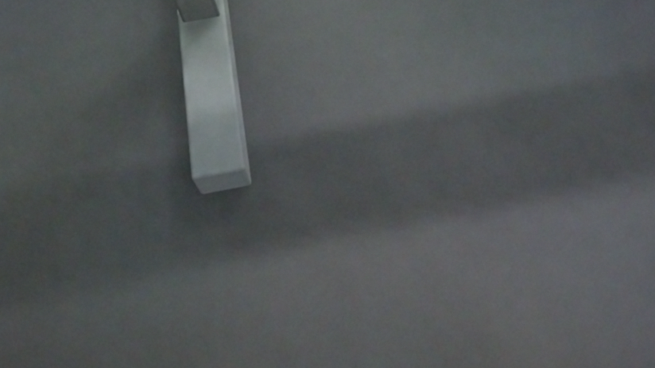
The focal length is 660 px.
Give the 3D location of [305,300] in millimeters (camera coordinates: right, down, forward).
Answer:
(-19, 104, 593)

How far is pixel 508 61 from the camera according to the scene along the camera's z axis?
27.02 inches

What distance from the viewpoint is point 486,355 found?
558 mm

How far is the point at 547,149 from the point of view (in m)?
0.64

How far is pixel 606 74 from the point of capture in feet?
2.20

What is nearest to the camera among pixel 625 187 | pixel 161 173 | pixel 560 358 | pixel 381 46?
pixel 560 358

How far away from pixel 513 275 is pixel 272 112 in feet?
0.95

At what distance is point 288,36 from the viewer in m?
0.72

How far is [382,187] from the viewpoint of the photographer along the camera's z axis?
63.5 cm

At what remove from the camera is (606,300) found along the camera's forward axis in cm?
56.9

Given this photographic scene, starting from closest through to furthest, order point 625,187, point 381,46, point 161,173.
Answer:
point 625,187 → point 161,173 → point 381,46

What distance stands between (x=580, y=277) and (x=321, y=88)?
31.6cm

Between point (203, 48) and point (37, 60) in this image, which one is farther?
point (37, 60)

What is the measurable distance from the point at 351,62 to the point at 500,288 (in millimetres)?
284

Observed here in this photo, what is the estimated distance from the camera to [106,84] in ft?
2.35

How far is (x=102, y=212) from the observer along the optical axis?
64.9cm

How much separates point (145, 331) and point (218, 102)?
0.22m

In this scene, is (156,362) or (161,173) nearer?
(156,362)

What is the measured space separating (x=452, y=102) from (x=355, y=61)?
113 millimetres

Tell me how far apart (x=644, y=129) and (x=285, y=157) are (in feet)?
1.17

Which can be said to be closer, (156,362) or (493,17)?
(156,362)

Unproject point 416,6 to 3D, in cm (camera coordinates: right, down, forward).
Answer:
(10.0, -19.7, 72.8)

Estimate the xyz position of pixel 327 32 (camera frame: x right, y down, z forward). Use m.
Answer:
(0.001, -0.166, 0.722)
